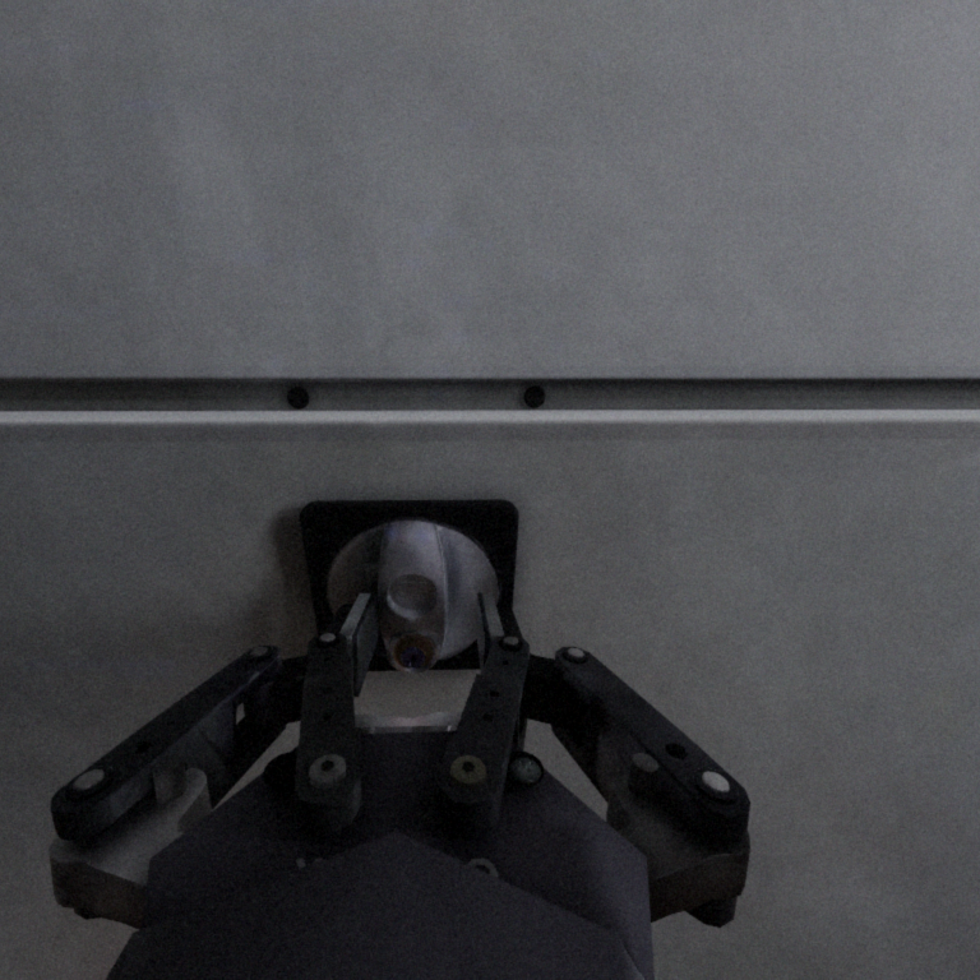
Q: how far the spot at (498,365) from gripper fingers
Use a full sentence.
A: The spot at (498,365) lies roughly 15.1 cm from the fingertips.
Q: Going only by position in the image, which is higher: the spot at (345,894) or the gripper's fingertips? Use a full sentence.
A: The gripper's fingertips are higher in the image.
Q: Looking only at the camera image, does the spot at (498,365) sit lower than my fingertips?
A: No.
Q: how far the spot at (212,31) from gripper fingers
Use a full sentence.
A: The spot at (212,31) lies roughly 30.3 cm from the fingertips.
